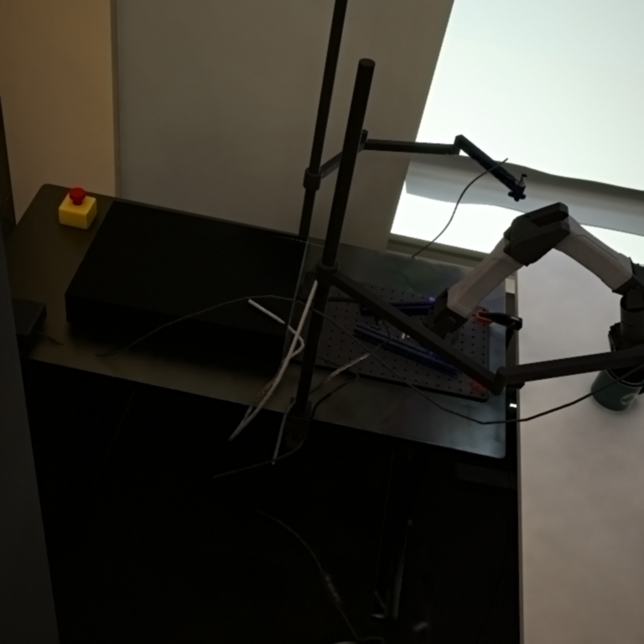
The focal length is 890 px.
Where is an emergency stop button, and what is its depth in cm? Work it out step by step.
Location: (80, 216)
Opposite edges: (62, 200), (93, 219)
Apparent span = sqrt((93 - 62)**2 + (219 - 200)**2) = 36 px
Physical span ~ 8.5 cm
Depth = focal length * physical span / apparent span = 890 * 8.5 / 36 = 210.1 cm
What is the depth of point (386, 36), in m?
2.218
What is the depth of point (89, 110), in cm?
242.4
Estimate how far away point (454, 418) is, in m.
1.925
